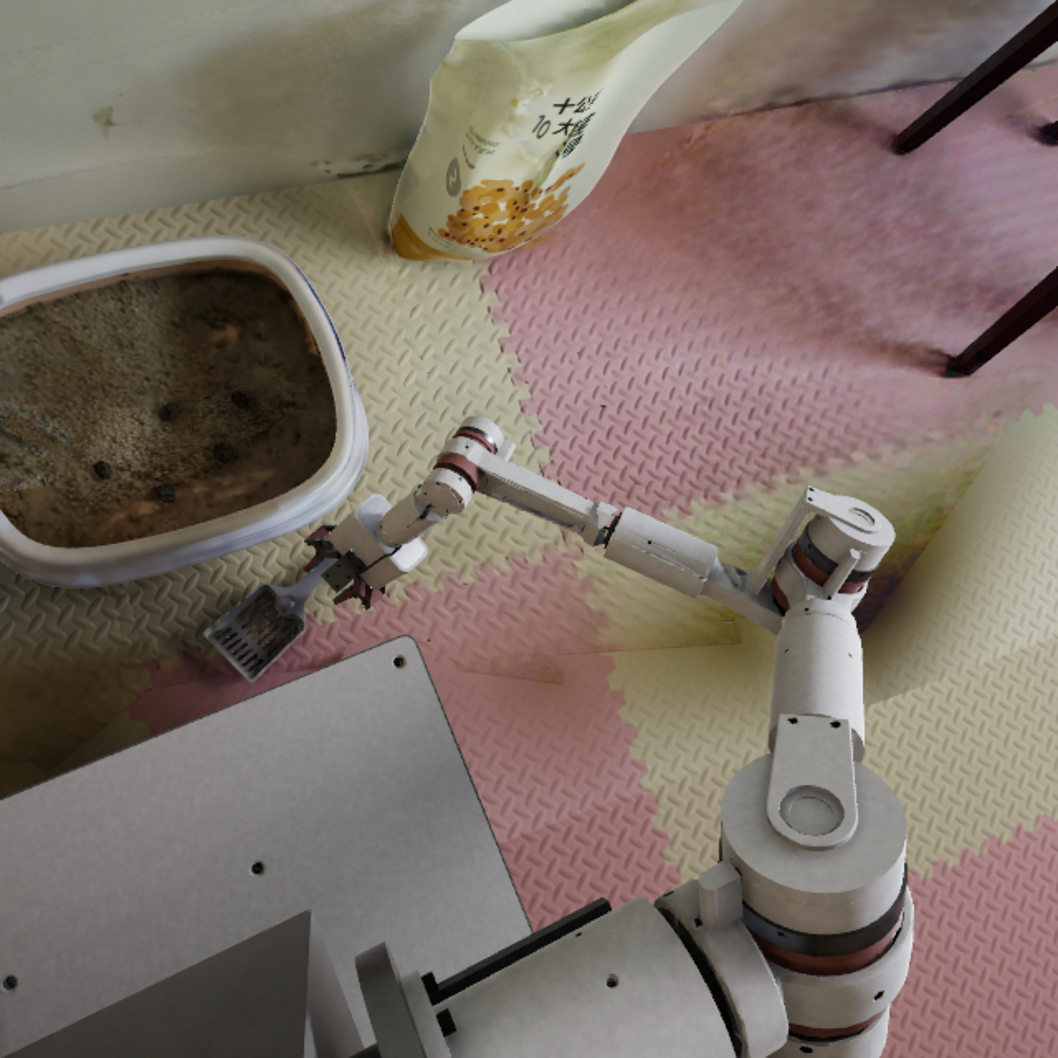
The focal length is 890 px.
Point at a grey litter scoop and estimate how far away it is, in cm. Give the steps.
Pixel: (283, 599)
Edge pixels: (258, 585), (303, 631)
Span in pixels = √((303 − 258)² + (631 − 585)²) = 64 px
Real span ≈ 8.2 cm
Distance = focal length × real span ÷ span in pixels = 890 × 8.2 ÷ 64 = 114.0 cm
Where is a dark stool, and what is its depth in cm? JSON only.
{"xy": [941, 116], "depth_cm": 140.2}
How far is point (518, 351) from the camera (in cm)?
126.9
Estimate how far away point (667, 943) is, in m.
0.411
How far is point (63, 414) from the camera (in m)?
1.090
